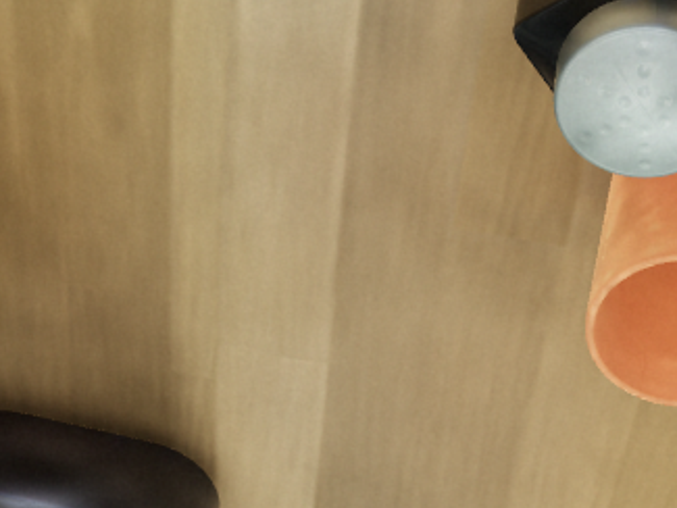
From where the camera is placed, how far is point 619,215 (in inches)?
12.23

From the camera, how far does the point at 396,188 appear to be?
353 millimetres

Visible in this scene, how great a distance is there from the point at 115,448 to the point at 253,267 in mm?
73

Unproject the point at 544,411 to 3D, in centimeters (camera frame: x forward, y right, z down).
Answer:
(38.9, 5.3, 4.1)

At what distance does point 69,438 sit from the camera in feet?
1.356

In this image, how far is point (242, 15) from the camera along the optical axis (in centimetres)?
33.1

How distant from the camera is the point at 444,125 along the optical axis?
0.340 meters

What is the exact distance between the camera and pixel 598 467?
39.9cm

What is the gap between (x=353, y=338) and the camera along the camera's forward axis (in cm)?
38.4

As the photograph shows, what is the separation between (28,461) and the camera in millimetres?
405

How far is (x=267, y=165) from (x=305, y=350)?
0.189 ft

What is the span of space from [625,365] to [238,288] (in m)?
0.109

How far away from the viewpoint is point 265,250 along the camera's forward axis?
0.371 m

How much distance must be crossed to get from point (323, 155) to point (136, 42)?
0.159 feet

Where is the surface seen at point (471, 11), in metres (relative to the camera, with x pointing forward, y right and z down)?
(0.321, 0.028, -0.051)

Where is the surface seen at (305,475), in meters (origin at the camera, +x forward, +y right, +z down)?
(0.419, -0.009, 0.061)
